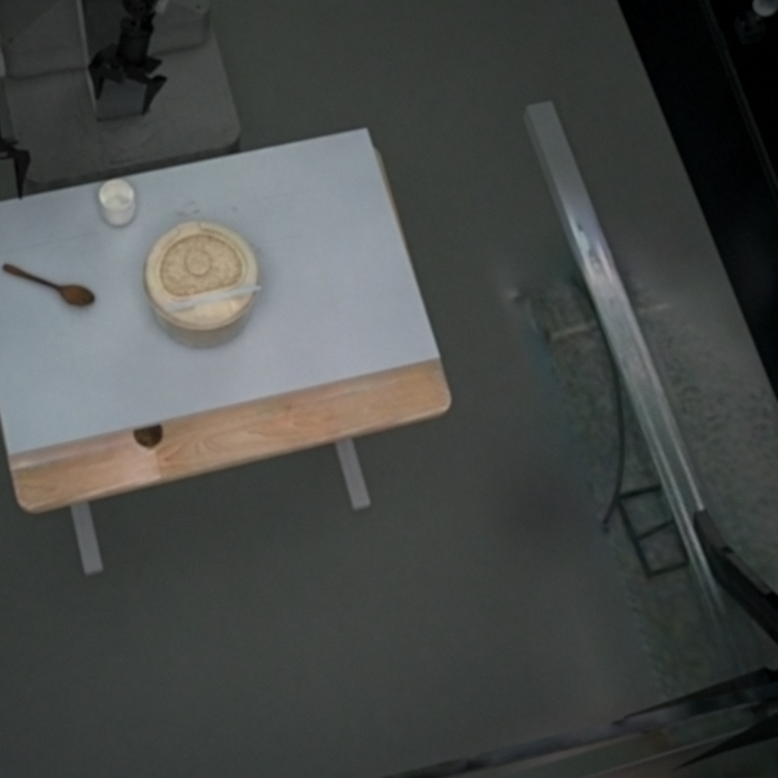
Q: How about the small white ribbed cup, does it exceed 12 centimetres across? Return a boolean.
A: False
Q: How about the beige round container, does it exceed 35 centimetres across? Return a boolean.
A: False
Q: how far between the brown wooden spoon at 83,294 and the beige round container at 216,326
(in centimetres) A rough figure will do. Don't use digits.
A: Thirty centimetres
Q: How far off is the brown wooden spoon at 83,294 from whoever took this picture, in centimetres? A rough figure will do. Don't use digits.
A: Two hundred eighty-five centimetres
